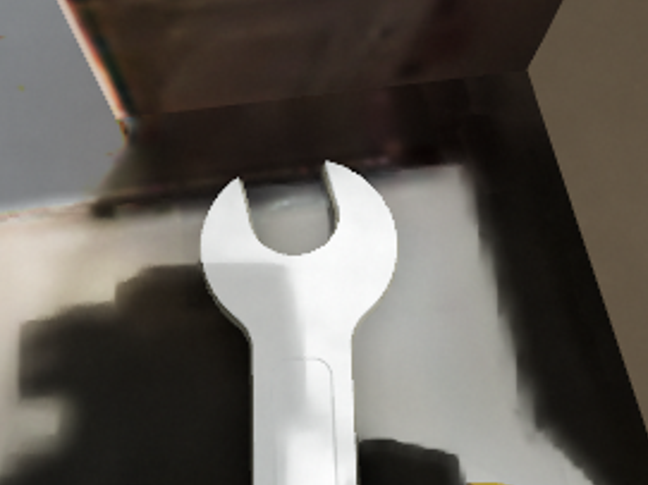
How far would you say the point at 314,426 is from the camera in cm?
12.3

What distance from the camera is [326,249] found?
144 millimetres

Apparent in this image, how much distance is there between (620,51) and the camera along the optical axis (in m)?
0.14

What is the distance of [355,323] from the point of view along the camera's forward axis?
13.5cm

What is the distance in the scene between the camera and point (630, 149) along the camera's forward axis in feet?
0.44

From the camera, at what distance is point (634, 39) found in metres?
0.13

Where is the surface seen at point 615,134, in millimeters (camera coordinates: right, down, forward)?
(69, -24, 140)

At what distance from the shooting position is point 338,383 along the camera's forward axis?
0.421ft

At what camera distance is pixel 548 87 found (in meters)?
0.17

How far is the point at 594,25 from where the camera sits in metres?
0.15
